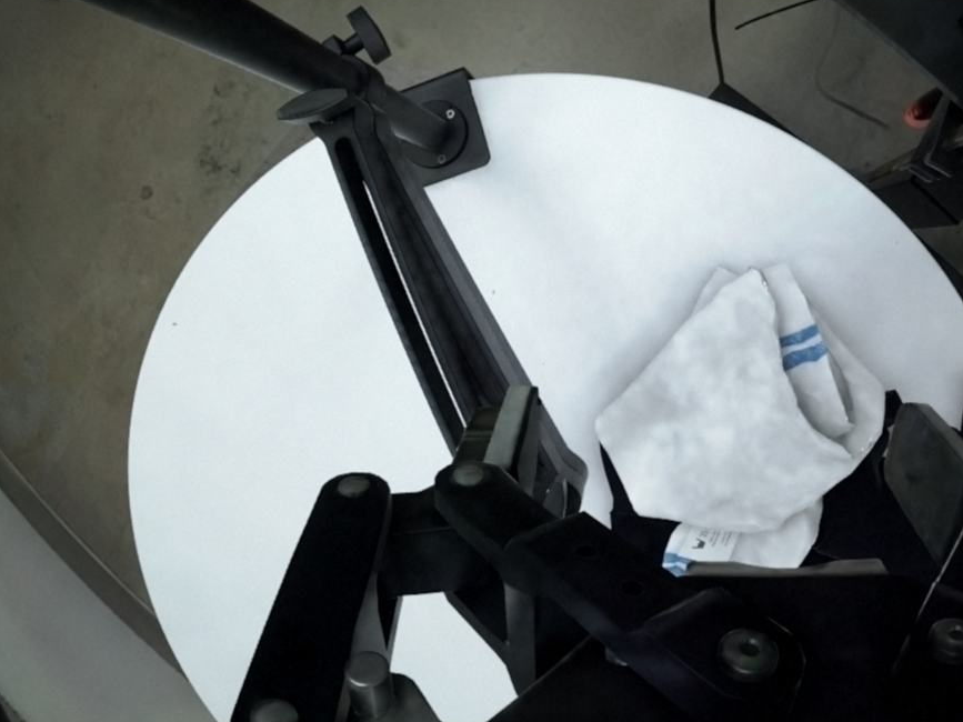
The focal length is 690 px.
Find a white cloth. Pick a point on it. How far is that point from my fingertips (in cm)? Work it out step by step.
Where the fingertips would meet: pixel (713, 409), depth ~ 16.8 cm
White cloth: pixel (766, 388), depth ~ 46.9 cm
Forward = object depth - fingertip depth = 46.9 - 16.8 = 30.1 cm
Right of the fingertips ~ 9.6 cm
Down from the fingertips ~ 2.4 cm
Straight-line distance = sqrt(forward**2 + right**2 + down**2) = sqrt(30.1**2 + 9.6**2 + 2.4**2) = 31.7 cm
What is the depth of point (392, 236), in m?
0.311
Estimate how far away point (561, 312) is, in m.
0.554
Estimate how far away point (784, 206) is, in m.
0.529
